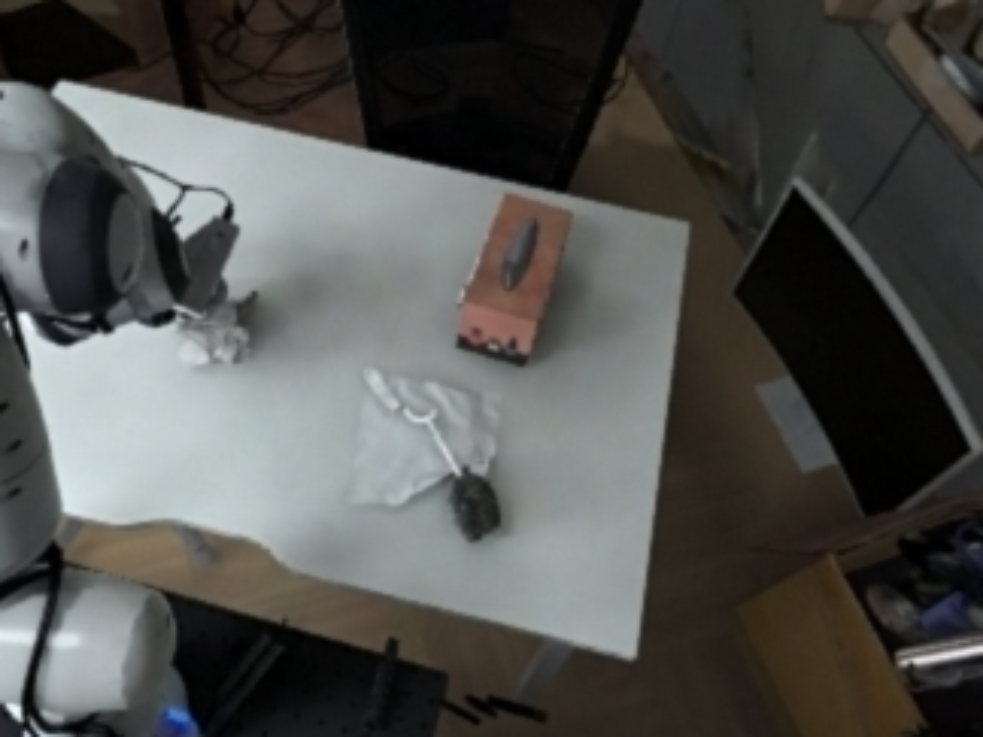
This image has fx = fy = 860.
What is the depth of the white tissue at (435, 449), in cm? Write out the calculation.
True size ≈ 19.9 cm
Endpoints: (358, 437), (491, 458)
Size in the image = √((491 − 358)² + (458 − 437)²) = 135 px
Distance = focal length × true size / size in the image = 860 × 19.9 / 135 = 126.8 cm
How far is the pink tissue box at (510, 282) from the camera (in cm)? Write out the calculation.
True size ≈ 26.7 cm
Endpoints: (485, 357), (538, 200)
Size in the image = √((538 − 485)² + (357 − 200)²) = 166 px
Distance = focal length × true size / size in the image = 860 × 26.7 / 166 = 138.3 cm
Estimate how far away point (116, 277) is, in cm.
57.8
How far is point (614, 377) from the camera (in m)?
1.37
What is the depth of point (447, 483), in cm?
125.6
